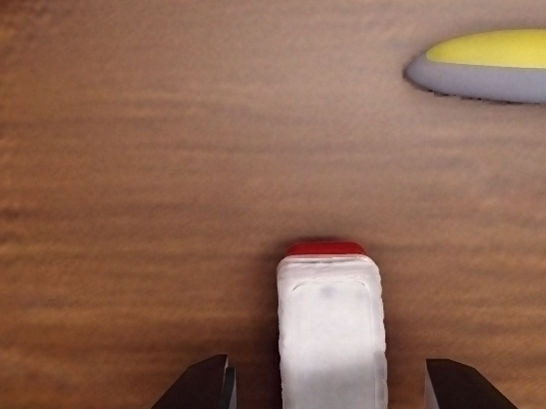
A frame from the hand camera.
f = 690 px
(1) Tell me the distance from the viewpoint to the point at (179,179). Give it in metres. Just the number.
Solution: 0.206
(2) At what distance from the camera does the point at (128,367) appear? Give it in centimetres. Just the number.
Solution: 21.6
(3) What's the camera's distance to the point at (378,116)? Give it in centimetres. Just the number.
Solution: 20.0
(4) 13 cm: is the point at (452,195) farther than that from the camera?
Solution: yes
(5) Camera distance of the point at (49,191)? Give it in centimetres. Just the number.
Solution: 20.9
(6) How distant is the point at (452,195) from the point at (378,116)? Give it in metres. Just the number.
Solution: 0.032
